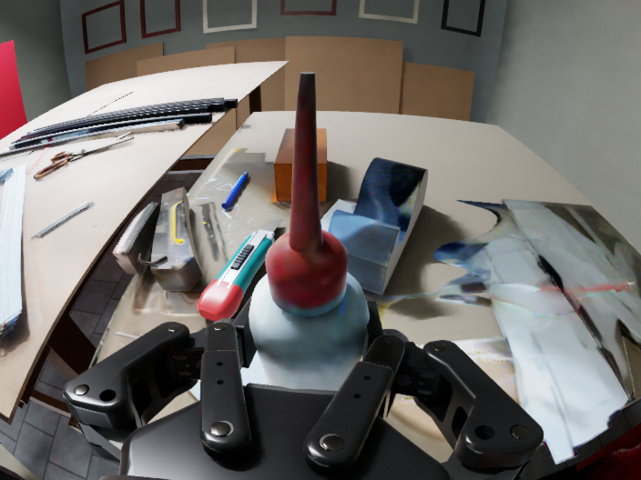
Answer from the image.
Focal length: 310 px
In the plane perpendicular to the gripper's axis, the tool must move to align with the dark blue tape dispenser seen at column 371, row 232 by 4.0 cm right and 2.1 cm up.
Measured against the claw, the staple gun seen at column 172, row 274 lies left.
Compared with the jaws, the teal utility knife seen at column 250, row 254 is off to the left.
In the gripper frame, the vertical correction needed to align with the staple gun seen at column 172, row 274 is 1.3 cm down.
